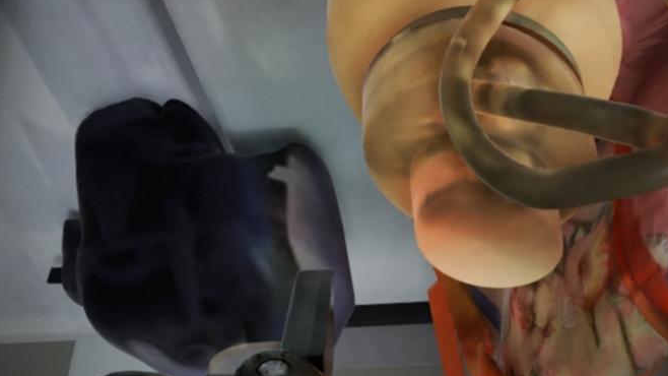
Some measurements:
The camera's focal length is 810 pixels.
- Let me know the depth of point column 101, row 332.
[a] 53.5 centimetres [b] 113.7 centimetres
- a
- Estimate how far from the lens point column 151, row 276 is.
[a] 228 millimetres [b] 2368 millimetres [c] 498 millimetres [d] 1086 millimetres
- c
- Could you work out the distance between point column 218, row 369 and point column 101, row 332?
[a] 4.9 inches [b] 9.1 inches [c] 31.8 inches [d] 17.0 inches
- d
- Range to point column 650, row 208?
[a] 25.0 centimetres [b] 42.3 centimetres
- a
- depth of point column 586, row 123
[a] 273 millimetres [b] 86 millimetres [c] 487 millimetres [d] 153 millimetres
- d
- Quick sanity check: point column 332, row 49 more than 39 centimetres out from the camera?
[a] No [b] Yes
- a
